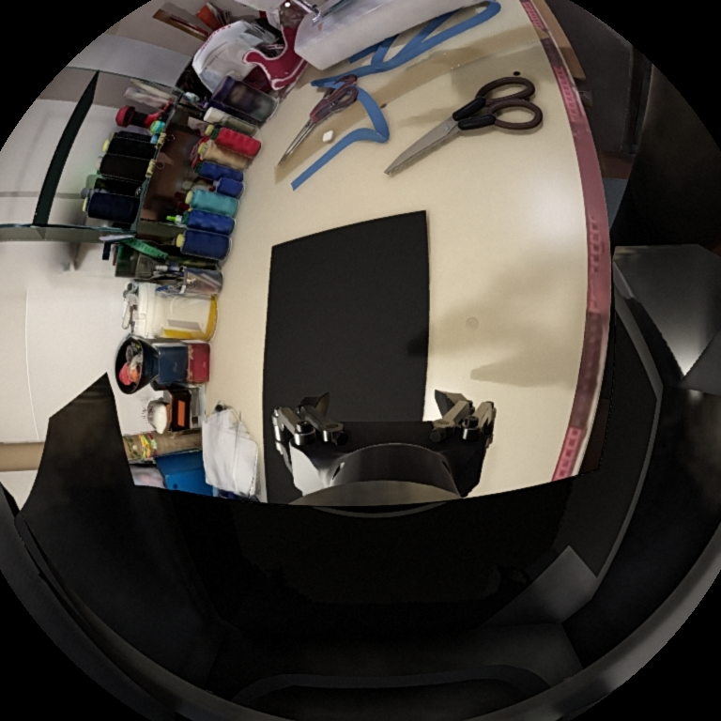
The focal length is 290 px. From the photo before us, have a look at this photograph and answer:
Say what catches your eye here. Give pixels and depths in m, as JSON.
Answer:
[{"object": "teal thread cone", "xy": [204, 200], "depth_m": 0.448}, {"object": "dark handled scissors", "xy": [518, 99], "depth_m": 0.176}, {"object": "navy thread cone", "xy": [219, 250], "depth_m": 0.503}, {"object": "blue tape", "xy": [419, 47], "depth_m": 0.230}, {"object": "black box", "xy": [189, 408], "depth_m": 0.575}]

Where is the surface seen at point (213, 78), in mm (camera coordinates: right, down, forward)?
(-323, -620, 350)

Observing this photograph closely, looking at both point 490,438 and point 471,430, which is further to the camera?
point 490,438

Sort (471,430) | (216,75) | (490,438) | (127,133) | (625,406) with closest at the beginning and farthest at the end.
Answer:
(625,406), (471,430), (490,438), (127,133), (216,75)

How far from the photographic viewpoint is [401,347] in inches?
11.56

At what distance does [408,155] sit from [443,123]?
58 millimetres

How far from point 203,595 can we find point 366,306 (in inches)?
12.30

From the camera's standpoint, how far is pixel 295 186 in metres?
0.393

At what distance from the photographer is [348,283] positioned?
331 mm

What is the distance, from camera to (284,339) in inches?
16.15

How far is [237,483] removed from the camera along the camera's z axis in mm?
464

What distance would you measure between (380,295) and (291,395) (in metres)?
0.199

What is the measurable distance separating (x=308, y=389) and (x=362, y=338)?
0.373ft

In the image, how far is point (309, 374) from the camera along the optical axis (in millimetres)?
380

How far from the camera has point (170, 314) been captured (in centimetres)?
47.8

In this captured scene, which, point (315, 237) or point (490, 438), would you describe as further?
point (315, 237)

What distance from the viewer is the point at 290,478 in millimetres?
422

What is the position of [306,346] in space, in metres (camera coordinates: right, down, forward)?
(-0.073, -0.018, 0.382)
